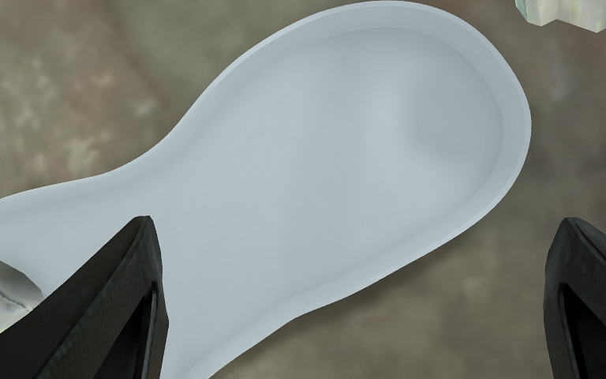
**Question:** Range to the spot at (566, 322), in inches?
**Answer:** 4.2 in.

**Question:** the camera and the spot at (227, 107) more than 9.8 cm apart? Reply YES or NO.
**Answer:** YES.

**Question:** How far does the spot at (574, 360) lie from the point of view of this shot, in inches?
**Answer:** 4.1 in.

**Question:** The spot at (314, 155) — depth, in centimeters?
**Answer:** 23.0 cm.

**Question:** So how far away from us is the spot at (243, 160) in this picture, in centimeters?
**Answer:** 23.4 cm.

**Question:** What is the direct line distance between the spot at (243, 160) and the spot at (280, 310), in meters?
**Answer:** 0.060 m.

